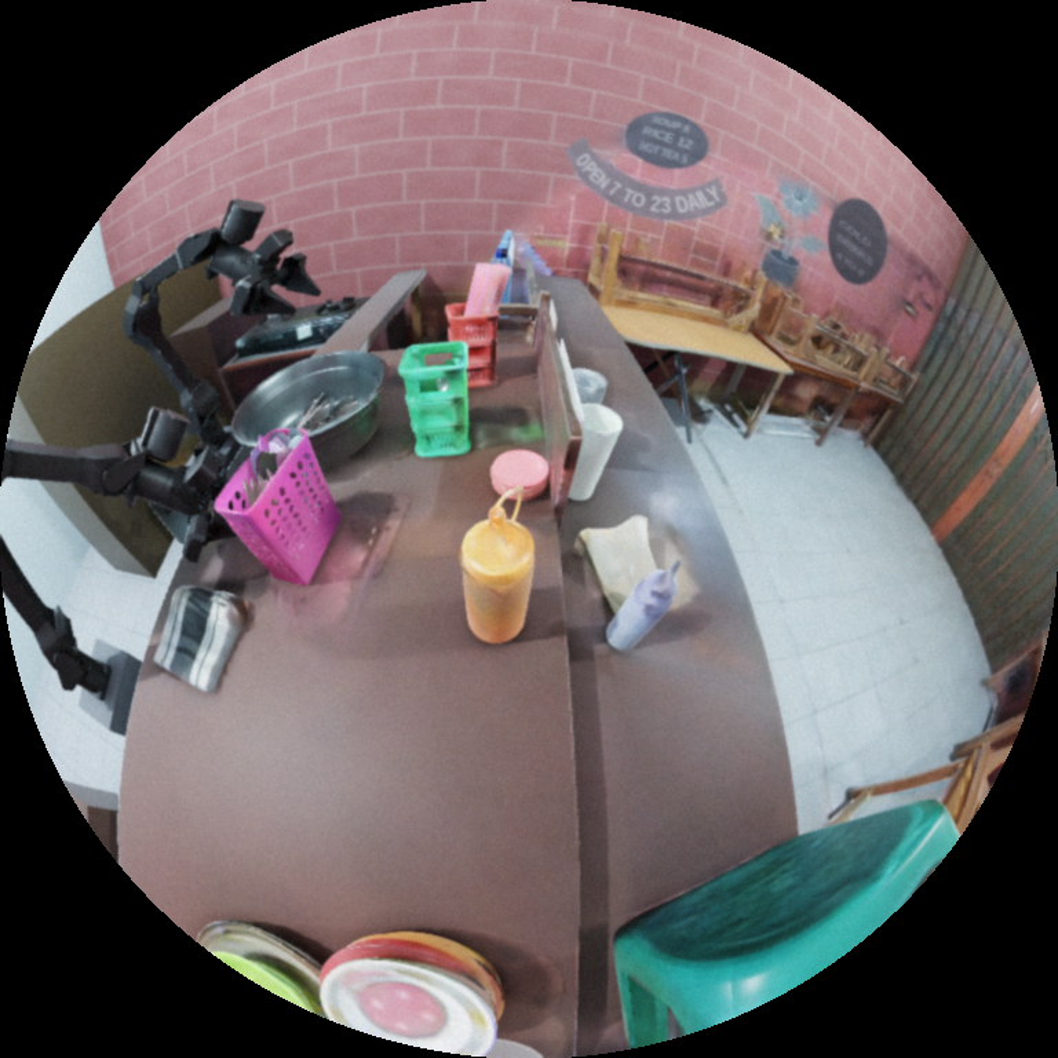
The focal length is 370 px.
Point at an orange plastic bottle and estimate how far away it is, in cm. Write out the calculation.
Location: (500, 620)
Endpoints: (464, 590), (527, 601)
Span in pixels = √((527 - 464)² + (601 - 590)²) = 64 px
Real span ≈ 6.0 cm
Distance from the camera = focal length · real span / span in pixels = 370 · 6.0 / 64 = 34.7 cm
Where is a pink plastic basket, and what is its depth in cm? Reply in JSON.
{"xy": [298, 528], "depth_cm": 39.3}
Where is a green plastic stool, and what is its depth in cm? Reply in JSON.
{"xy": [710, 901], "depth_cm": 20.0}
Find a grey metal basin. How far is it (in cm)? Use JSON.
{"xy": [332, 372], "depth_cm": 64.4}
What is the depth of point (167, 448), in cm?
31.3
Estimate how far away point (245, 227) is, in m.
0.291
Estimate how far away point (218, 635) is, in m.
0.344
